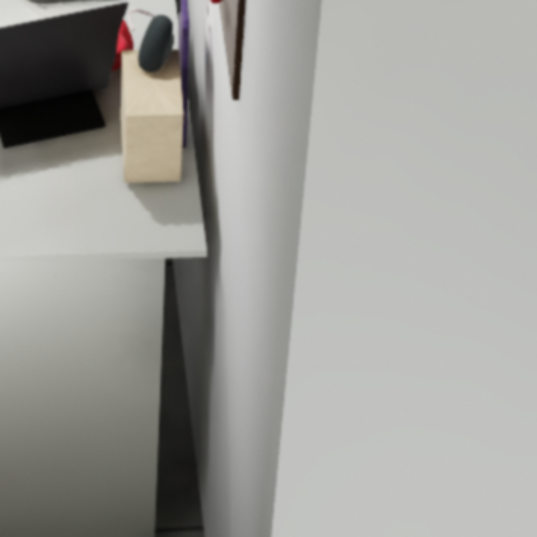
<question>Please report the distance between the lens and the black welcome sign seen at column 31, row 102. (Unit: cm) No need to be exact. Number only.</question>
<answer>454</answer>
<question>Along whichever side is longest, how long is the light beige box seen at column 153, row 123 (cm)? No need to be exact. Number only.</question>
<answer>18</answer>
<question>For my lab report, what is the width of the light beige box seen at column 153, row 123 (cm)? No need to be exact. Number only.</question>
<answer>10</answer>
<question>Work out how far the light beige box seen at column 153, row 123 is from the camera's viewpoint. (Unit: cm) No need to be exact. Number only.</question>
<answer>433</answer>
